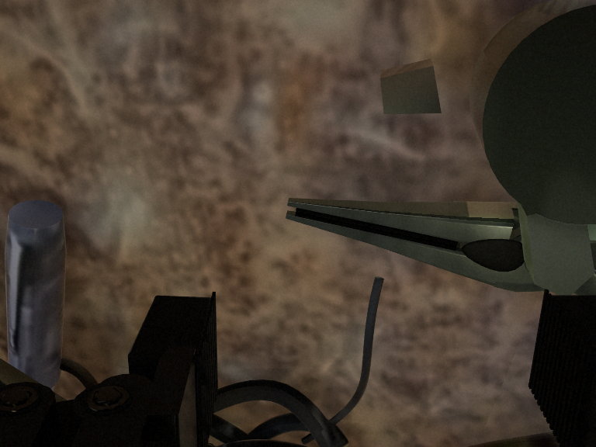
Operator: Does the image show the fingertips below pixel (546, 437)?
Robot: No.
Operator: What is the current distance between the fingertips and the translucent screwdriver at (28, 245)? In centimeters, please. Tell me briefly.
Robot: It measures 10.0 cm.
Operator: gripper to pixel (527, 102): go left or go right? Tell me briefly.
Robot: That's right.
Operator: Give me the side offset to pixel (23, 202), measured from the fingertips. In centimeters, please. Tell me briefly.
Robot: From here, 8.0 cm to the left.
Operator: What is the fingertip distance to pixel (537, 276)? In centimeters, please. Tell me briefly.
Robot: I estimate 4.4 cm.
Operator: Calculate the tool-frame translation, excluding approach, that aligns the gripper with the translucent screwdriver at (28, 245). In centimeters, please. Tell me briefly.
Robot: It's 7.7 cm to the left and 1.3 cm down.
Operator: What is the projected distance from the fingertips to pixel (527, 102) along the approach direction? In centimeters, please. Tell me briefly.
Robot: Approx. 2.4 cm.
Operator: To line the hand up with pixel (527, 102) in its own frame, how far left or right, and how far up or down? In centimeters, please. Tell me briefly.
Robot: Move 2.6 cm to the right and 3.1 cm up.
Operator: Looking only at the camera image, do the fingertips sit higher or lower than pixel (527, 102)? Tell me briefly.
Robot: In the camera image, the fingertips appear lower than pixel (527, 102).
